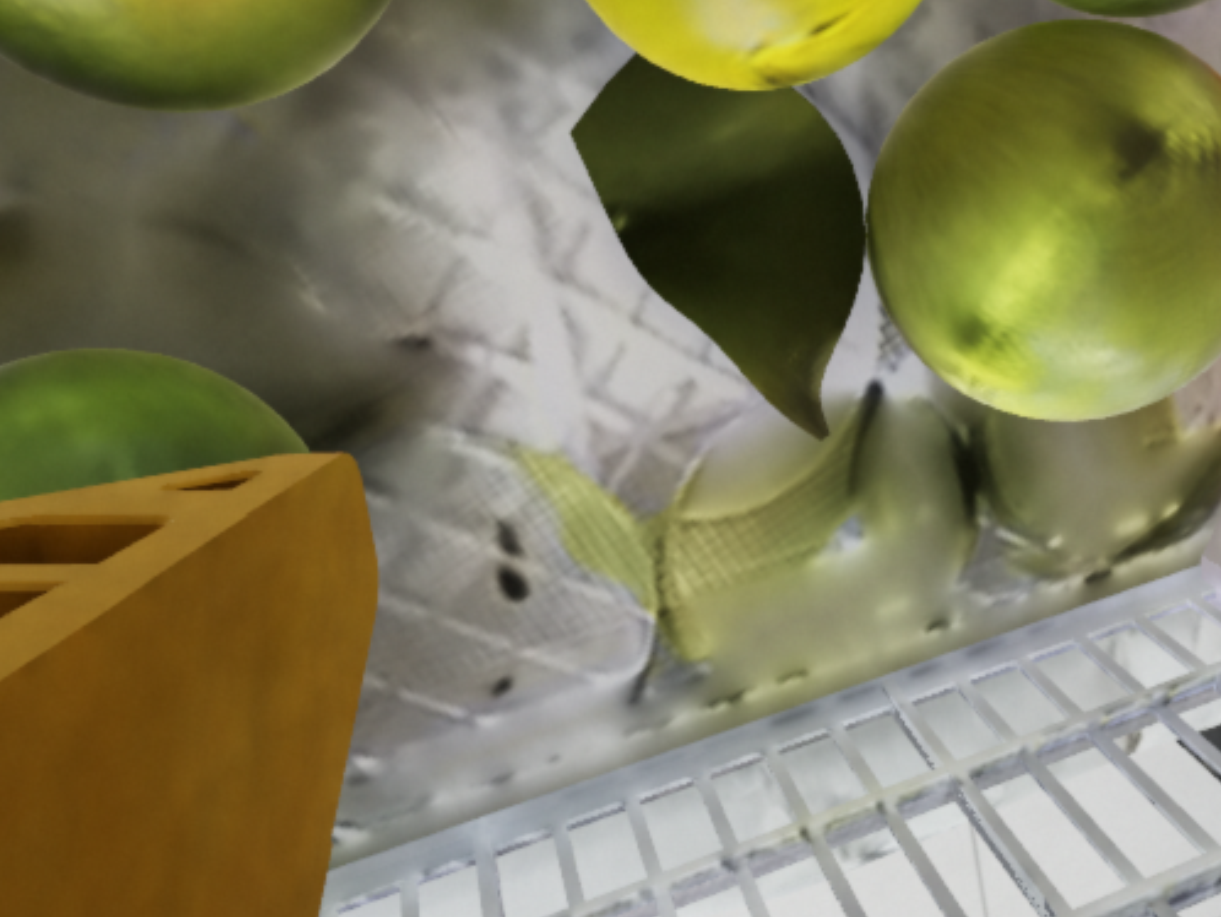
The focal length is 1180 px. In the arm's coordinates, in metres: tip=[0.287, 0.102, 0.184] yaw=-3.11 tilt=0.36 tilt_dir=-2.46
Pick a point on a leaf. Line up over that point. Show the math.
Leaf: pixel (736, 241)
Going straight down, the gripper lands at: (601, 244)
Gap right in the image ≈ 0.022 m
Gap up in the image ≈ -0.001 m
Image right, in the arm's axes = (cos(yaw), sin(yaw)) = (cos(-3.11), sin(-3.11)) = (-1.000, -0.032)
Image up, in the arm's axes = (-sin(yaw), cos(yaw)) = (0.032, -1.000)
Move = gap right * image right + gap up * image up = 0.022 * (-1.000, -0.032) + (-0.001) * (0.032, -1.000) = (-0.022, 0.000) m
New position = tip + move = (0.287, 0.102) + (-0.022, 0.000) = (0.265, 0.102) m
Length of the move = sqrt((-0.022)^2 + 0.000^2) = 0.022 m
Already lined up (within 0.02 m)? 0.022 >= 0.02, so no
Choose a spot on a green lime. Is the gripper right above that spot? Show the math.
Green lime: pixel (1106, 221)
Going straight down, the gripper lands at: (601, 244)
Gap right in the image ≈ 0.056 m
Gap up in the image ≈ 0.011 m
Image right, in the arm's axes = (cos(yaw), sin(yaw)) = (cos(-3.11), sin(-3.11)) = (-1.000, -0.032)
Image up, in the arm's axes = (-sin(yaw), cos(yaw)) = (0.032, -1.000)
Move = gap right * image right + gap up * image up = 0.056 * (-1.000, -0.032) + 0.011 * (0.032, -1.000) = (-0.056, -0.013) m
New position = tip + move = (0.287, 0.102) + (-0.056, -0.013) = (0.231, 0.089) m
Length of the move = sqrt((-0.056)^2 + (-0.013)^2) = 0.057 m
Lined up (within 0.02 m)? 0.057 >= 0.02, so no
